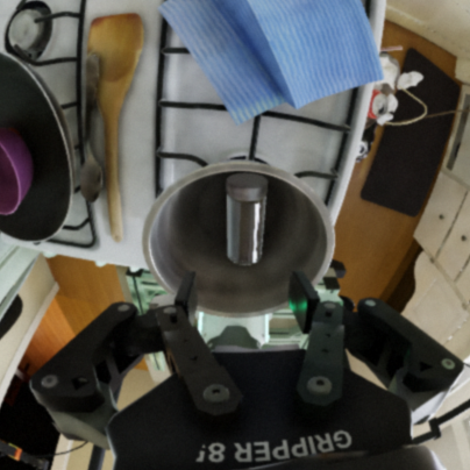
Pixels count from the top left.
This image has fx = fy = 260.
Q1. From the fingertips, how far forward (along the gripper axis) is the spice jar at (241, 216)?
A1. roughly 11.4 centimeters

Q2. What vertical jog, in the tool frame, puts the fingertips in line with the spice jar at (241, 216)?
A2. 1.7 centimeters up

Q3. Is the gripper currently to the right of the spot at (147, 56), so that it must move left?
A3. yes

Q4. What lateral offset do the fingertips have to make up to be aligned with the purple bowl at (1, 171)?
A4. 34.0 centimeters left

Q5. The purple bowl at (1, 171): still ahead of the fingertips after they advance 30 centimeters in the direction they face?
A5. no

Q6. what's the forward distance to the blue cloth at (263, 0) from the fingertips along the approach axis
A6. roughly 5.2 centimeters

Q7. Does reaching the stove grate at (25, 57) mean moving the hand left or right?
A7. left

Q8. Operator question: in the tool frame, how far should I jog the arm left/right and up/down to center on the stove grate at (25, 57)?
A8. 25.3 centimeters left / 21.9 centimeters up

